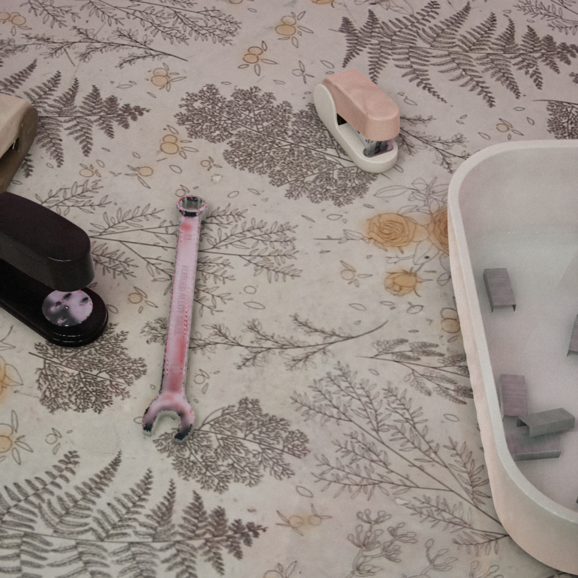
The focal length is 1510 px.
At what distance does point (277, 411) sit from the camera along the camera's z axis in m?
0.772

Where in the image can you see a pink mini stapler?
(357,97)

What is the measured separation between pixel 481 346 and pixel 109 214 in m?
0.247

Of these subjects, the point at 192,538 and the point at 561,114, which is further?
the point at 561,114

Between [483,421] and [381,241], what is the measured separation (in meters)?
0.165

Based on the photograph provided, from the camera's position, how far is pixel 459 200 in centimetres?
80.7

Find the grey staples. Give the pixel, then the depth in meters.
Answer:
(554,423), 0.760 meters

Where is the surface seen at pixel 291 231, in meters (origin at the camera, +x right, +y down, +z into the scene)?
(0.001, -0.033, 0.856)

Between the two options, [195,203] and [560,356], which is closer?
[560,356]

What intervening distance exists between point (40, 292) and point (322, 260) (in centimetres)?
15.7

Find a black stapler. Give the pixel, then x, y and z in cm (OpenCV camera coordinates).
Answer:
(70, 317), at (-11.5, 1.5, 79.2)

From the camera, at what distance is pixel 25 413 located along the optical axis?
29.99 inches

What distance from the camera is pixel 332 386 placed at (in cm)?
78.5

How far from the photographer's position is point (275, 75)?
942 millimetres

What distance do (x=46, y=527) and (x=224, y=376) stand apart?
12.6 cm

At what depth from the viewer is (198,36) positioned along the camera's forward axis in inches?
37.88

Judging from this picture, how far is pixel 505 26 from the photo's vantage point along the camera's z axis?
3.242 ft

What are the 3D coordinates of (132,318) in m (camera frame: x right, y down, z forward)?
(-0.084, 0.016, 0.807)

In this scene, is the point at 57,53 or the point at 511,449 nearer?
the point at 511,449

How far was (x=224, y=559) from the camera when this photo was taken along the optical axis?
713mm

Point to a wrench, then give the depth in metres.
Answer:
[177, 346], 0.787 metres
